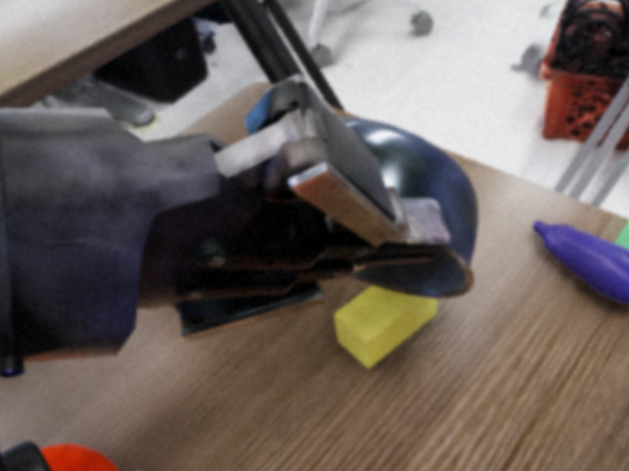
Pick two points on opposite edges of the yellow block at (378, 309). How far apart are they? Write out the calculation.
Real span ≈ 4.0 cm
Edges: (364, 291), (404, 341)
Apparent span = sqrt((404 - 364)^2 + (341 - 291)^2) = 64 px
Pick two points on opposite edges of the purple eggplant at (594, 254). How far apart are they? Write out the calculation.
Real span ≈ 2.8 cm
Edges: (582, 279), (602, 239)
Apparent span = sqrt((602 - 582)^2 + (279 - 239)^2) = 45 px
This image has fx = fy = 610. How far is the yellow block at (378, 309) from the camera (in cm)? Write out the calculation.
Distance from the camera = focal length * real span / apparent span = 610 * 4.0 / 64 = 38.1 cm
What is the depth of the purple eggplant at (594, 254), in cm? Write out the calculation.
Distance from the camera = focal length * real span / apparent span = 610 * 2.8 / 45 = 38.0 cm
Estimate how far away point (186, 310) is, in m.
0.234
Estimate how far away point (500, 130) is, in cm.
166.5
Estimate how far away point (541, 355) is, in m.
0.366
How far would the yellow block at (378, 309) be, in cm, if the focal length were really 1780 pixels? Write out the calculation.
Distance from the camera = focal length * real span / apparent span = 1780 * 4.0 / 64 = 111.2 cm
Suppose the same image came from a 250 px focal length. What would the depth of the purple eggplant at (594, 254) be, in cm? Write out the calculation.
Distance from the camera = focal length * real span / apparent span = 250 * 2.8 / 45 = 15.6 cm
